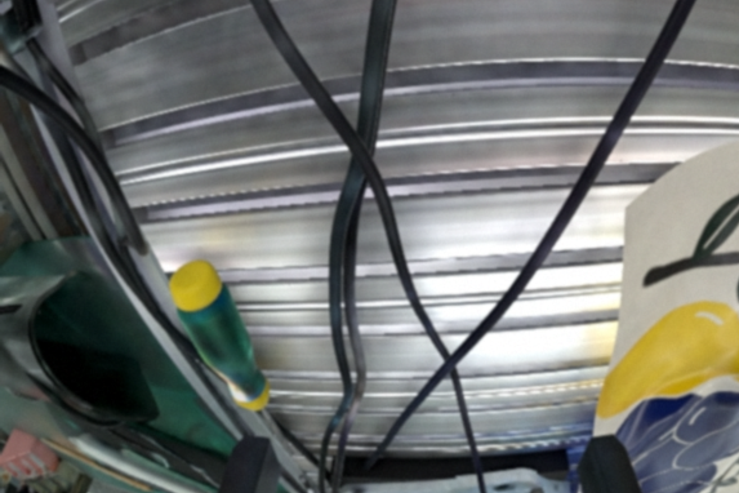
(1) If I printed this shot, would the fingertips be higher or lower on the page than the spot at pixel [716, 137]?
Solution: lower
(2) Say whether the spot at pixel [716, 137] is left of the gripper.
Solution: no
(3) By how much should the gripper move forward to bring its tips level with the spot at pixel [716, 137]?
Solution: 76 mm
